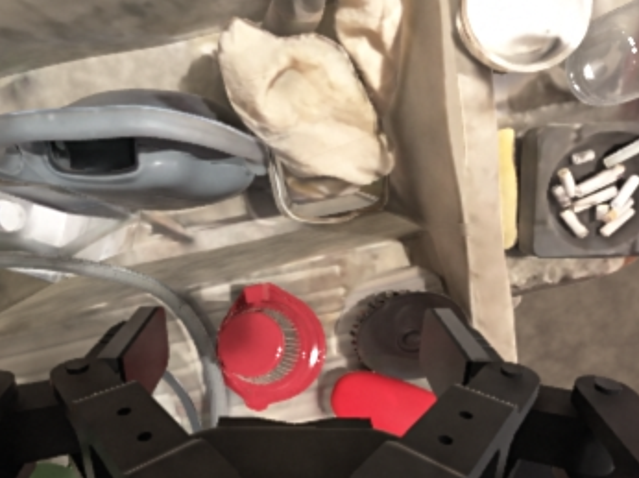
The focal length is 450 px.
Input: How wide does the large cream rag near (314,128) measure? Roughly is fine.
Output: ~10 cm.
